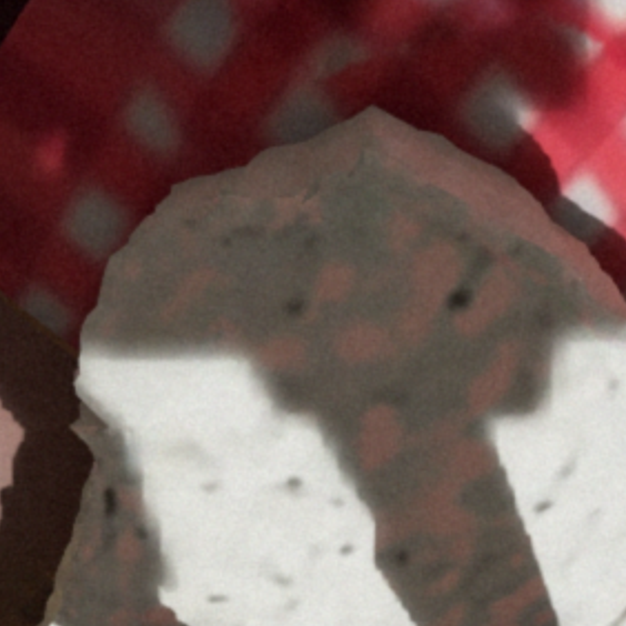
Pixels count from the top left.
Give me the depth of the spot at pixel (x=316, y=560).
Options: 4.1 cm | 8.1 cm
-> 8.1 cm
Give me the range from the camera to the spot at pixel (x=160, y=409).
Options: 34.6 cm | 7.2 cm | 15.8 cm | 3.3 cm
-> 7.2 cm
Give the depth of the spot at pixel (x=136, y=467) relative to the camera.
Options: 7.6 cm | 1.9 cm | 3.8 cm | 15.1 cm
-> 7.6 cm
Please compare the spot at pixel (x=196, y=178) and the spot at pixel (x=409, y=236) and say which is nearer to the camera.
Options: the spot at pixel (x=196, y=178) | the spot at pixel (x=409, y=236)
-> the spot at pixel (x=409, y=236)
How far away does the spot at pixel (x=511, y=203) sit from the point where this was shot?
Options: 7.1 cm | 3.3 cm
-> 7.1 cm
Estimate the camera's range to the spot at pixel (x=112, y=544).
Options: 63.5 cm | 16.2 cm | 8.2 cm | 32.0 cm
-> 8.2 cm
